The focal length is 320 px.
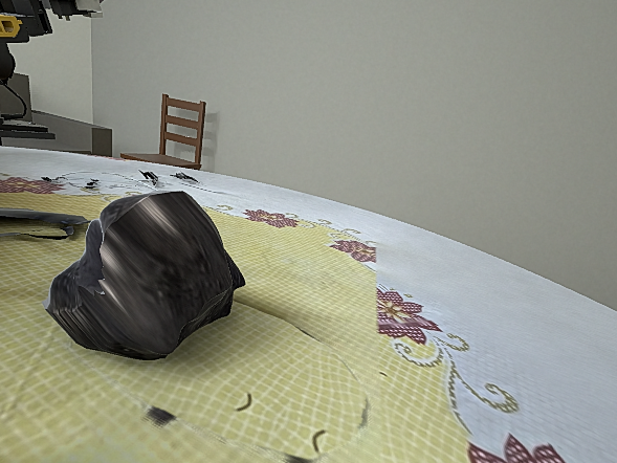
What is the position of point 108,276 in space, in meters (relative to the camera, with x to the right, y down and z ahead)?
(-0.076, 0.017, 0.115)

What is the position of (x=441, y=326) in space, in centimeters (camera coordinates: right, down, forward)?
(9.0, 6.6, 22.2)

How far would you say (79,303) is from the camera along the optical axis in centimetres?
11.8

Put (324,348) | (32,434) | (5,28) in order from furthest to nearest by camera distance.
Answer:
(5,28) → (324,348) → (32,434)

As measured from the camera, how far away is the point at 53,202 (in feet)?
0.934

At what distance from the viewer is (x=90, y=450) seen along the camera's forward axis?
0.092 metres

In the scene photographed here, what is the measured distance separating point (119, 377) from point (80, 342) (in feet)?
0.079

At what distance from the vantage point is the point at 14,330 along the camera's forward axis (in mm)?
130

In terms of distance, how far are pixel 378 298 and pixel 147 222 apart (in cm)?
17.5

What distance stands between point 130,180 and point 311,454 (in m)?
0.423

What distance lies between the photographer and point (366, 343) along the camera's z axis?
18.2cm

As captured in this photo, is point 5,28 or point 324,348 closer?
point 324,348

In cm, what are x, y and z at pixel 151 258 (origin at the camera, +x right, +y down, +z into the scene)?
(-6.1, 1.1, 11.9)

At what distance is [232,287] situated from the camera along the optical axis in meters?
0.170

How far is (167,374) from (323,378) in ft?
0.228

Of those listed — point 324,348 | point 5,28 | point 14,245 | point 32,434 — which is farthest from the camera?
point 5,28

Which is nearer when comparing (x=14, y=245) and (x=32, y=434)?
(x=32, y=434)

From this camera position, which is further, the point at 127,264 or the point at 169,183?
the point at 169,183

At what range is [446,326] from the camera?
0.224 meters

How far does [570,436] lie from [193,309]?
0.179m

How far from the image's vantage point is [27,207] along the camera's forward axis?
0.260m

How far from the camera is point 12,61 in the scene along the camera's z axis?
1.723ft

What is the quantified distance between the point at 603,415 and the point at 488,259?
273mm
